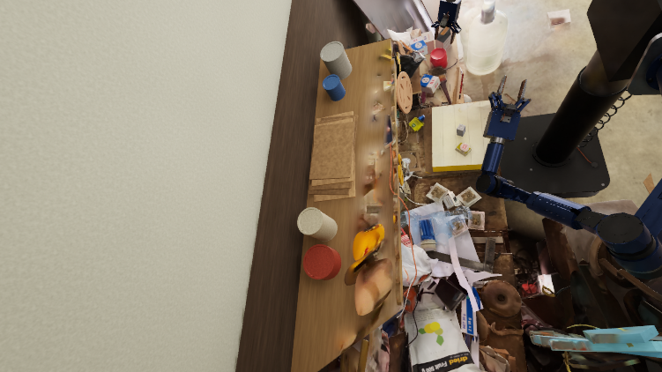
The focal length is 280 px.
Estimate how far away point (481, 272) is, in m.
1.021
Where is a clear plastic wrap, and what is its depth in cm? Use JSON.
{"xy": [442, 225], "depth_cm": 109.4}
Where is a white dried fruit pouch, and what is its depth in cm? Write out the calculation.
Position in the image: (439, 339)
Edges: (410, 362), (463, 338)
Apparent size = √((463 - 410)² + (362 - 338)²) = 58 px
Actual size ≈ 19.1 cm
Depth = focal length · actual size / apparent size = 280 · 19.1 / 58 = 92.2 cm
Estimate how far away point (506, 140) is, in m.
0.882
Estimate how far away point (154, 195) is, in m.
0.475
